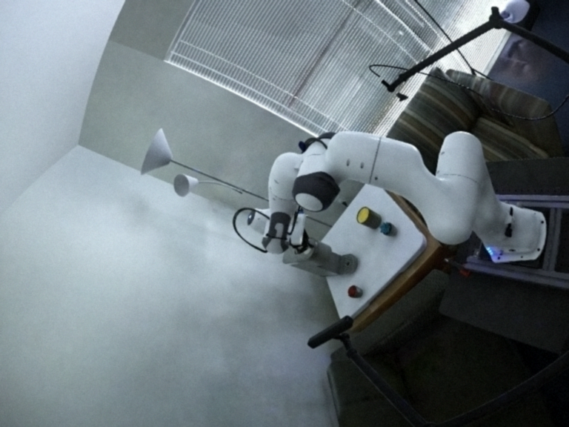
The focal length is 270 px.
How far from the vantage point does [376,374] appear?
54.7 centimetres

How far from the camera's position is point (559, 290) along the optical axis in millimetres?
430

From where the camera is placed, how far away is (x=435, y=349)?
0.962 meters

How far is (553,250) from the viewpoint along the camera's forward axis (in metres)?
0.457

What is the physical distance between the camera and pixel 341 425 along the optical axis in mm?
860

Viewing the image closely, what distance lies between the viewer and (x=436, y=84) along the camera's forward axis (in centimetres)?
113.9

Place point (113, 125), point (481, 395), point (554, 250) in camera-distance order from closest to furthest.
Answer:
point (554, 250)
point (481, 395)
point (113, 125)

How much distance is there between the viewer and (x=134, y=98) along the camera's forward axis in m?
1.387

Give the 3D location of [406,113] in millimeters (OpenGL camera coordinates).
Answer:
(662, 541, -1272)

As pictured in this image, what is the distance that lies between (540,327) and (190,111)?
1932 millimetres

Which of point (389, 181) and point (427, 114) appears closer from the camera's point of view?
point (389, 181)

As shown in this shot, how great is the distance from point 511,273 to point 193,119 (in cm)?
175.2

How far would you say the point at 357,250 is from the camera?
138.0 cm

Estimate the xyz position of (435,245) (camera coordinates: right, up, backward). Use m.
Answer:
(0.639, -0.137, -0.999)

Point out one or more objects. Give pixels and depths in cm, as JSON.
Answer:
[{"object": "dark candle jar", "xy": [367, 215], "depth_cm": 127.2}]

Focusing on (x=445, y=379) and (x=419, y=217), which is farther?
(x=419, y=217)

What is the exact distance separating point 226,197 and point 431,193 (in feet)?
5.239

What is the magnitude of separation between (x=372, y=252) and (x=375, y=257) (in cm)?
4.3
